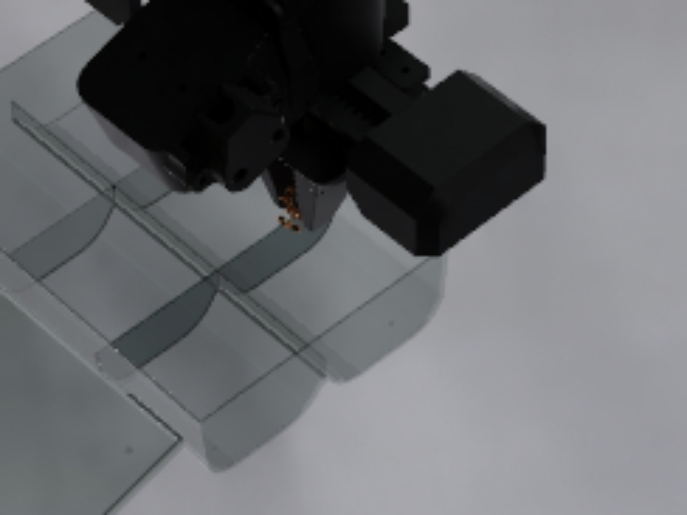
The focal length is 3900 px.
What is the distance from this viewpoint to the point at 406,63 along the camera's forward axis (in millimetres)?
1339

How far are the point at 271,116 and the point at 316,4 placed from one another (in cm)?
4.4

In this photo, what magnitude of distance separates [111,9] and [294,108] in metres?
0.10

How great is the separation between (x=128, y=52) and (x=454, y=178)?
117 mm

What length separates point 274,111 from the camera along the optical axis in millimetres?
1279

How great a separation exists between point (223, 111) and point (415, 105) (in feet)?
0.21

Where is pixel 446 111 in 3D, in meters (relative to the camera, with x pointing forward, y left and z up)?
(1.307, -0.034, 0.049)

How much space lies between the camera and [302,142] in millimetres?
1341

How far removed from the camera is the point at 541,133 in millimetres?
1310

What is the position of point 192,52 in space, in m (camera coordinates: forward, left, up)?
(1.294, 0.050, 0.068)

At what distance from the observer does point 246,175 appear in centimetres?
128.4

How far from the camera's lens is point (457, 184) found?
1.29 m

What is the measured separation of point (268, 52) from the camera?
129.2 centimetres

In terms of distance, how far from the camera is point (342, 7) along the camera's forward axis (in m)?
1.30

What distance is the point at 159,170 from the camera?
1295 millimetres

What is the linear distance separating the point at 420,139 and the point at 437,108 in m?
0.01

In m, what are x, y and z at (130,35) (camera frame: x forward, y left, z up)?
(1.303, 0.071, 0.074)
